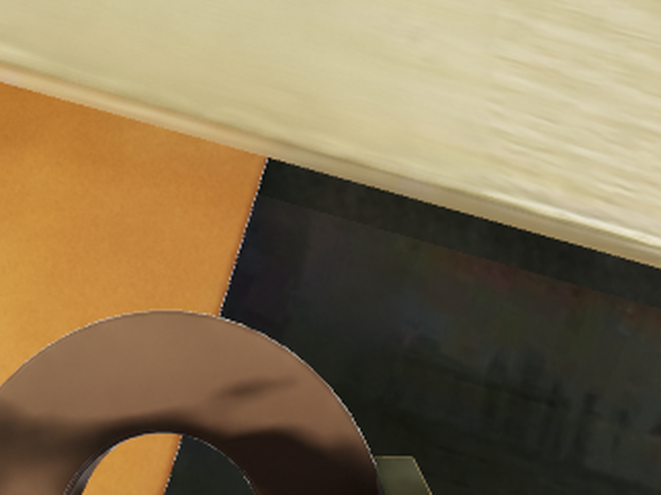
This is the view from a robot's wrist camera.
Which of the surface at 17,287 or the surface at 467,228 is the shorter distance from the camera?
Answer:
the surface at 17,287
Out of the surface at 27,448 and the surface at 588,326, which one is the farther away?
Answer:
the surface at 588,326
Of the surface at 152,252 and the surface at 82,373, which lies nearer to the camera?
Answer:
the surface at 82,373
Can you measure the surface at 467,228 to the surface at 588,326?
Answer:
186 millimeters
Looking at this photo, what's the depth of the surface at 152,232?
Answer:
434 millimeters
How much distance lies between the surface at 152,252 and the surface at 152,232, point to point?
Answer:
11 millimeters
